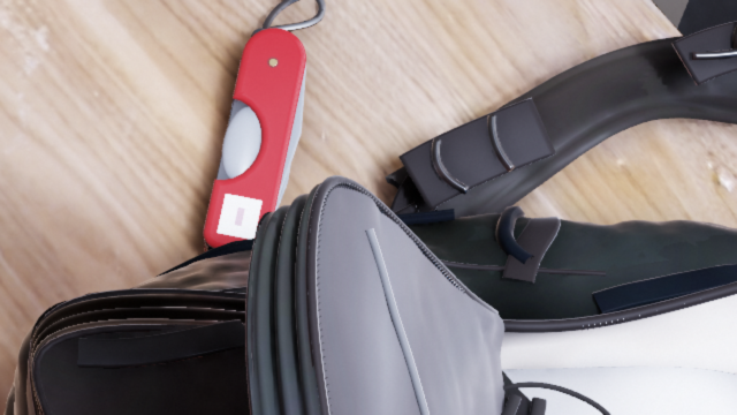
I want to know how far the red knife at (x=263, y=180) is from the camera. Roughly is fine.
approximately 1.2 metres
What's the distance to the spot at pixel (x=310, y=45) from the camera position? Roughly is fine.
approximately 1.3 metres
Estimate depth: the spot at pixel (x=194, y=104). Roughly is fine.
approximately 1.3 metres
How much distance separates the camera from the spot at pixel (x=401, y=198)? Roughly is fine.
approximately 1.2 metres
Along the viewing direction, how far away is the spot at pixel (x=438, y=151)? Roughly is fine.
approximately 1.2 metres
